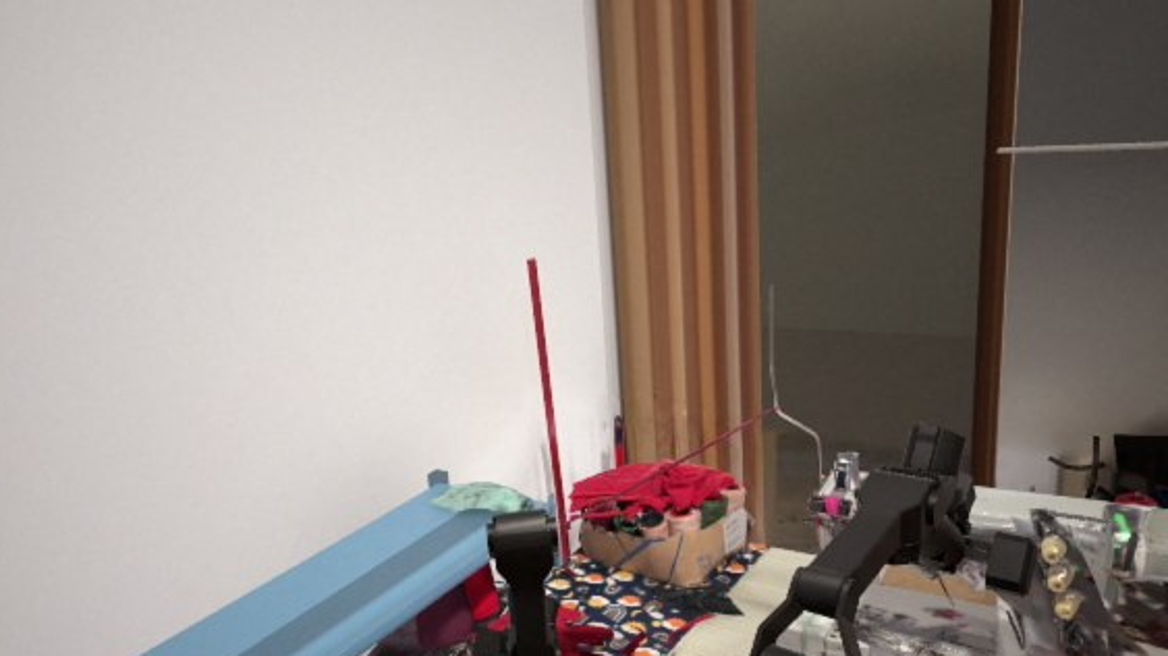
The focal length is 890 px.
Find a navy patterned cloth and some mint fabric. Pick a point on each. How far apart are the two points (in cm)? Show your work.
Navy patterned cloth: pixel (596, 590), depth: about 167.3 cm
Mint fabric: pixel (505, 495), depth: about 174.6 cm
Gap in the image plane: about 24.0 cm
Depth gap = 174.6 - 167.3 = 7.3 cm
Total distance = sqrt(gap in the image plane^2 + depth gap^2) = sqrt(24.0^2 + 7.3^2) = 25.1 cm
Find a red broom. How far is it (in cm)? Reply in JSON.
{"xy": [546, 399], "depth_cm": 214.8}
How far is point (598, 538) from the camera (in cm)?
173.1
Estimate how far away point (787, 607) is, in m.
0.783
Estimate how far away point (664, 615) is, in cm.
157.1
